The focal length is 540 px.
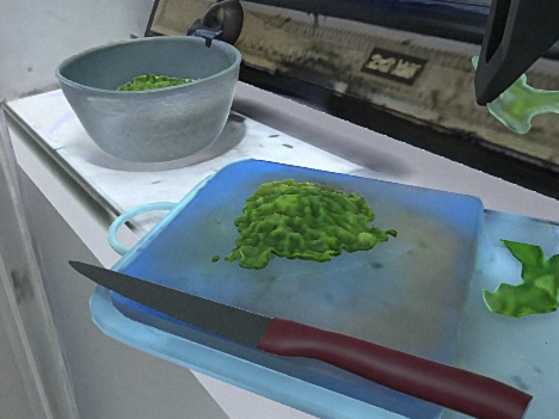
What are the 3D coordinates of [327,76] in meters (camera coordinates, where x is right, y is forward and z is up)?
(0.034, 0.457, 0.106)

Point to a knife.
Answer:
(491, 394)

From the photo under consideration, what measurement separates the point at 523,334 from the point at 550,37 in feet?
0.541

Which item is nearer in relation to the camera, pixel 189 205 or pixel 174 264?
pixel 174 264

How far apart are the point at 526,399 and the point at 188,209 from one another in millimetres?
203

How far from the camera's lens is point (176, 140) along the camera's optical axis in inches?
17.15

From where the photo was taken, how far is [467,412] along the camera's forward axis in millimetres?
209

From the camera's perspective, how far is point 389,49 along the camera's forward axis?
42.4cm

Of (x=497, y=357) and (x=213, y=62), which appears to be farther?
(x=213, y=62)

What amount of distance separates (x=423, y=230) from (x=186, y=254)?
131 mm

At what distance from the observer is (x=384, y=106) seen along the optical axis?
423 mm

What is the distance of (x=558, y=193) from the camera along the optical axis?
34.5 centimetres

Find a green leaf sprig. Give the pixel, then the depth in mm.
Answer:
[532, 103], 222 mm

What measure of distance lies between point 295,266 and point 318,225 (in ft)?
0.109

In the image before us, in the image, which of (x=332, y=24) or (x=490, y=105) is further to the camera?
(x=332, y=24)

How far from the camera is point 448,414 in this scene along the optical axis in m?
0.244

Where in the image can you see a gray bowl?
(189, 119)

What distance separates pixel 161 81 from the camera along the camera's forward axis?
52.5cm

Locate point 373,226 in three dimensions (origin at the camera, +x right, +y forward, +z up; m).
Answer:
(0.049, 0.320, -0.010)

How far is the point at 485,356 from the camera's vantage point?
10.82 inches
